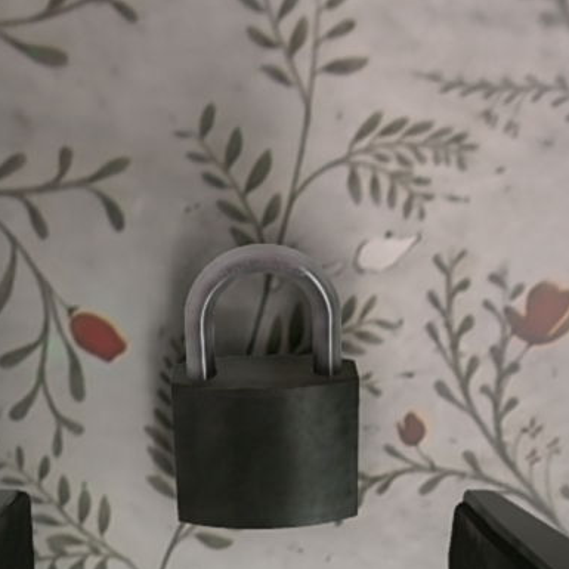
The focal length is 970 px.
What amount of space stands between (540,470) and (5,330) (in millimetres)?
103

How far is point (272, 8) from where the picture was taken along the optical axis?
0.505ft

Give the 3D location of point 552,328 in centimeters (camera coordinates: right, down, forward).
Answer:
(4.8, 0.8, 17.8)

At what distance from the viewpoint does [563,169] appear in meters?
0.17

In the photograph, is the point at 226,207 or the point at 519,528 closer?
the point at 519,528

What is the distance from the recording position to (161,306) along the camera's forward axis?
0.17 meters

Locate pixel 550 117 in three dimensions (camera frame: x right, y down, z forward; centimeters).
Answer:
(4.4, -2.8, 16.3)

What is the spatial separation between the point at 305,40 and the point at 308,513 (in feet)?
0.27

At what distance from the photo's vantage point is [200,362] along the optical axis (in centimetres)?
16.6

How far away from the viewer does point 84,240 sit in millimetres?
168

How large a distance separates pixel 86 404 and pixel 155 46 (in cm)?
6.7

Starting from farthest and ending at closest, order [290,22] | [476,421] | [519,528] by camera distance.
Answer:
[476,421]
[290,22]
[519,528]

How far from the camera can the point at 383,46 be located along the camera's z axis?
157 mm

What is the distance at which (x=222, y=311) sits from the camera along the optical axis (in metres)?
0.17

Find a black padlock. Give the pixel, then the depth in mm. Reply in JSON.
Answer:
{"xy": [238, 423], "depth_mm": 167}

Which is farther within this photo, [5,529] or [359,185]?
[359,185]

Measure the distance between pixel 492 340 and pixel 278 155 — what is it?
52mm

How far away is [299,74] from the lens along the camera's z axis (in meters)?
0.16
